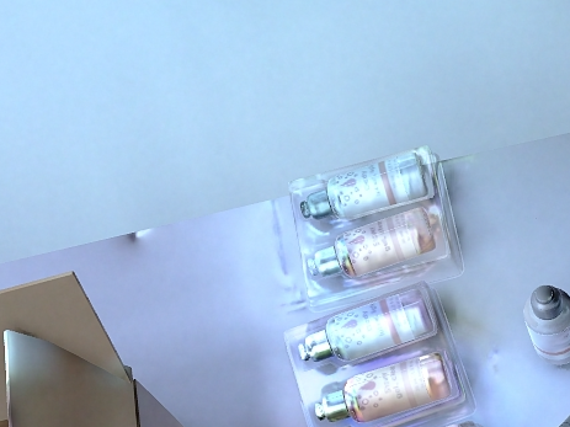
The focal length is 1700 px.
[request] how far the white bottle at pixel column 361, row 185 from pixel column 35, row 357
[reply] 0.234 m
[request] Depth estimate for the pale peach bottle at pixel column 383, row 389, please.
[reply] 0.954 m
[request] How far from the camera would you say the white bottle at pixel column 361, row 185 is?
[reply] 1.013 m
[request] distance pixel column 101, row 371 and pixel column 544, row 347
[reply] 0.244 m
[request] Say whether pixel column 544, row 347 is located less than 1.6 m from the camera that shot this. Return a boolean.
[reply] True
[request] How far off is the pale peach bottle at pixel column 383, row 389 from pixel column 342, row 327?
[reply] 0.046 m
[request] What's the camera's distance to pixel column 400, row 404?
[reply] 0.955 m
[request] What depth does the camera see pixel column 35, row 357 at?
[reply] 0.887 m
